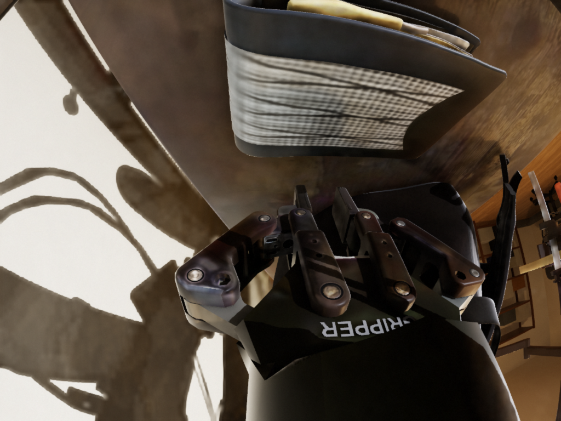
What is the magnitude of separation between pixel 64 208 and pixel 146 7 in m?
0.10

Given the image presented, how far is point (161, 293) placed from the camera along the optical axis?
0.17m

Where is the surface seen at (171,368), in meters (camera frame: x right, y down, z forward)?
(-0.089, 0.129, 0.162)

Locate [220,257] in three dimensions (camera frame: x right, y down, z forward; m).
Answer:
(-0.023, 0.018, 0.091)

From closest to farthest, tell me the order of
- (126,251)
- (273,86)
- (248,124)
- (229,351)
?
(273,86)
(248,124)
(126,251)
(229,351)

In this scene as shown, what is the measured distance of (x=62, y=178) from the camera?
9.0 centimetres

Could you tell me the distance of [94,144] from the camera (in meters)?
0.11

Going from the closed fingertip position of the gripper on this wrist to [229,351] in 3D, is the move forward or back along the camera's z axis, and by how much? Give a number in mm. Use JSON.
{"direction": "forward", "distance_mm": 134}

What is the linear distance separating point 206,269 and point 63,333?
86mm

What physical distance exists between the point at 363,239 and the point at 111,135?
0.16 meters

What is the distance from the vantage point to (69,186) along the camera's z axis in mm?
95

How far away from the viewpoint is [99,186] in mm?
119

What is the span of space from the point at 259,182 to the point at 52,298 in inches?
6.52

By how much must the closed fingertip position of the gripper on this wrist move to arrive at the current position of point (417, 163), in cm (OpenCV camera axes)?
(8.6, -3.1, 1.2)

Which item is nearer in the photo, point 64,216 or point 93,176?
point 64,216

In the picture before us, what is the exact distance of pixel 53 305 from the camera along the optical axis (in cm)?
7.5

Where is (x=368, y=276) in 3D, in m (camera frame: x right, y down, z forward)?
(0.034, 0.025, 0.089)

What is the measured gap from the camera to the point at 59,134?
0.09m

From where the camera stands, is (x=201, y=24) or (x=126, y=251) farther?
(x=126, y=251)

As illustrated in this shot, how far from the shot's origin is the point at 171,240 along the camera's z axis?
202 millimetres

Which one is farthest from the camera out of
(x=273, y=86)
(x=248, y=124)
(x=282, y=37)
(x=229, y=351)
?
(x=229, y=351)

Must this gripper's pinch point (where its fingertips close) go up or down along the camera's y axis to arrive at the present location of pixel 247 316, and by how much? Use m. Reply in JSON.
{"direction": "down", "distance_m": 0.041}

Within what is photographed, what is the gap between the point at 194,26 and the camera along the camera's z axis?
0.08m

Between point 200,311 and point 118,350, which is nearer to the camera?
point 200,311

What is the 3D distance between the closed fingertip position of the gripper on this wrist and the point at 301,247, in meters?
0.08

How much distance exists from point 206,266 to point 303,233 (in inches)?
1.58
